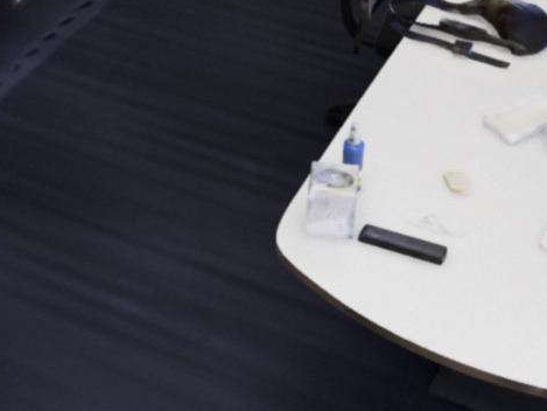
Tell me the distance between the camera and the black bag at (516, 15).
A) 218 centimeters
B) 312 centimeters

B

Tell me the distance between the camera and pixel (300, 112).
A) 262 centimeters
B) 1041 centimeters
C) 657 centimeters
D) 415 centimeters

D

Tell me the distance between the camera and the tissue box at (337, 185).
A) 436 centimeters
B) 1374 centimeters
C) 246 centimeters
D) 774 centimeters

C

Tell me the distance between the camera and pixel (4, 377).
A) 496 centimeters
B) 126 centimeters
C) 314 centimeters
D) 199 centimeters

C

